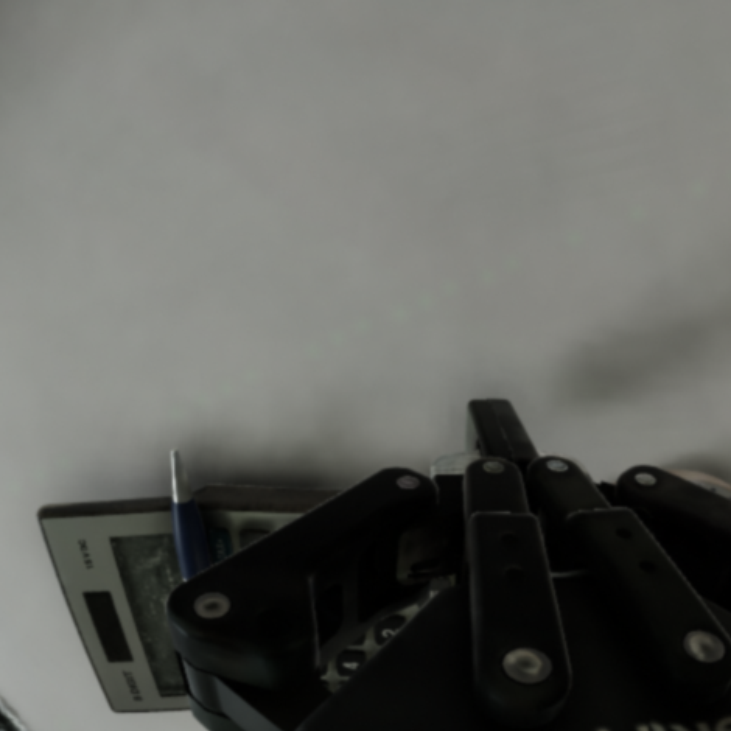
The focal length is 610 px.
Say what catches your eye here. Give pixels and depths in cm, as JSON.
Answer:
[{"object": "blue pen", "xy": [188, 559], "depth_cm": 17.4}]

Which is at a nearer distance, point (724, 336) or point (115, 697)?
point (724, 336)

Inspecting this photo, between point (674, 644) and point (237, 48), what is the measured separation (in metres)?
0.165

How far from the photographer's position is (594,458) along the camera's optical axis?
0.183 m

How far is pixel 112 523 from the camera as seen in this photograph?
177 millimetres

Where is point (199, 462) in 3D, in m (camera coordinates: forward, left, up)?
(0.193, 0.055, -0.032)

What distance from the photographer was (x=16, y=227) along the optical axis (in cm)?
16.9

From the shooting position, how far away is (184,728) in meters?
0.250

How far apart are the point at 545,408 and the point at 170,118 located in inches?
5.45

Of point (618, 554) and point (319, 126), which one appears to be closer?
point (618, 554)

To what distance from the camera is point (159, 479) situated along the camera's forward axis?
0.646ft

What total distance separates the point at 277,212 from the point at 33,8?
0.339ft

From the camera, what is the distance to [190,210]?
0.164 m

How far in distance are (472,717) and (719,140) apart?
6.33 inches

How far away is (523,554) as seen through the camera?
3.45 inches

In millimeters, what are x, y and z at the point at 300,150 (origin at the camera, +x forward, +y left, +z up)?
(157, 18, 58)

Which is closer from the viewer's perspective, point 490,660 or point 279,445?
point 490,660

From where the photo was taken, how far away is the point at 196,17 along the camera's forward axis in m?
0.144
